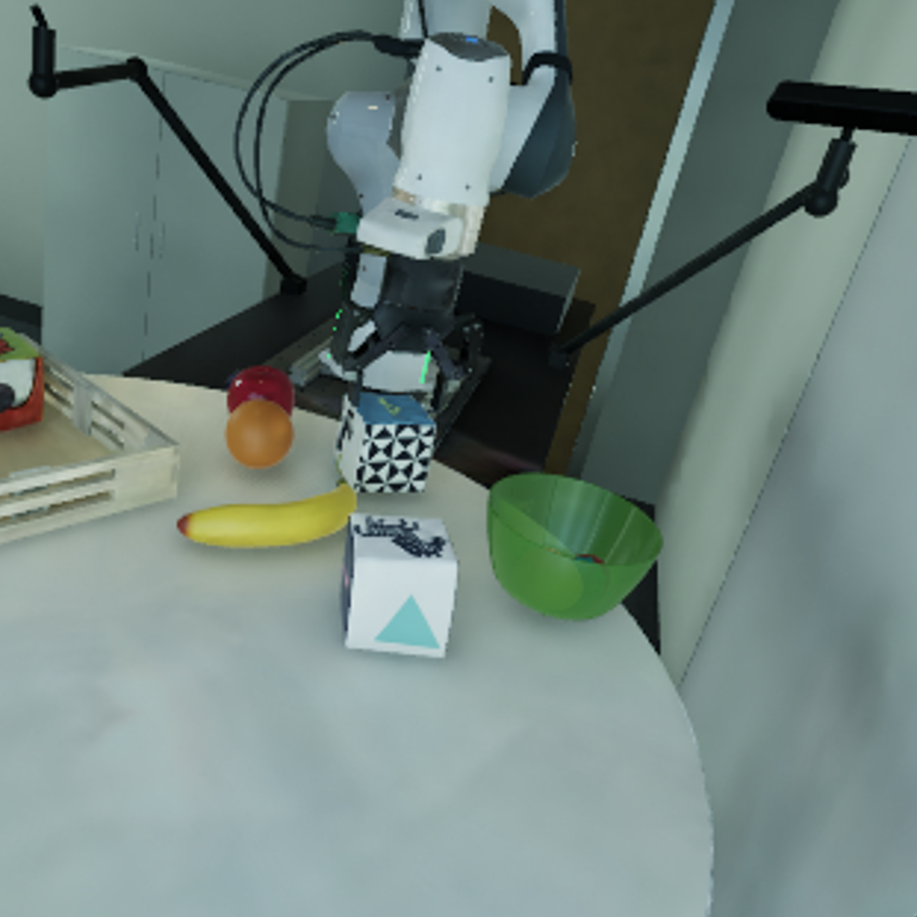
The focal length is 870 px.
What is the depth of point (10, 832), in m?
0.469
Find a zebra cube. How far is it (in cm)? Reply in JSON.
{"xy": [378, 611], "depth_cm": 65.1}
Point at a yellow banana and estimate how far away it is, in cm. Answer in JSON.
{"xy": [316, 523], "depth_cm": 77.3}
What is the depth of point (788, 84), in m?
0.970
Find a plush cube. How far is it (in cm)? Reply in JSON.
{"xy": [393, 458], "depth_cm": 88.2}
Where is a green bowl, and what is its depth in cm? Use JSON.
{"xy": [567, 523], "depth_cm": 82.4}
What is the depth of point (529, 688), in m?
0.665
